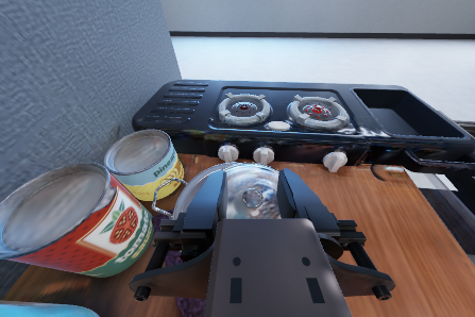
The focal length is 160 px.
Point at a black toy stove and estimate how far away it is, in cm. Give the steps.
Location: (207, 115)
Endpoints: (140, 108), (467, 133)
Span in the image = √((467 − 140)² + (133 − 108)²) = 328 px
True span ≈ 46.2 cm
Depth = focal length × true span ÷ span in the image = 160 × 46.2 ÷ 328 = 22.5 cm
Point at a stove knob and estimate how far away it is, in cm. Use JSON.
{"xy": [224, 150], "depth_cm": 20.9}
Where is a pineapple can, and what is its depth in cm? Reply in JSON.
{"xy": [146, 157], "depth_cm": 17.7}
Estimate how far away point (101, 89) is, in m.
0.220
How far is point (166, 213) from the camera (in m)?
0.142
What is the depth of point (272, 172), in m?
0.156
